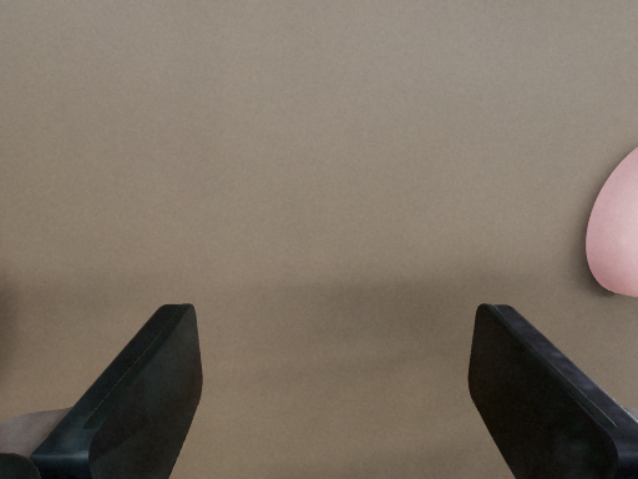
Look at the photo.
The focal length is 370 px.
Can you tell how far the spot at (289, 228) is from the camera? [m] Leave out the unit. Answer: 0.20
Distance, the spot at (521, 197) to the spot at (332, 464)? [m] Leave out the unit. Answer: 0.22
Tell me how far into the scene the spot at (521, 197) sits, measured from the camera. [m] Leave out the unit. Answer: 0.23
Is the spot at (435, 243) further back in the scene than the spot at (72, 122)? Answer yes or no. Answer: Yes.
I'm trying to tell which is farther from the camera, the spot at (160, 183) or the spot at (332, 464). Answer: spot at (332, 464)
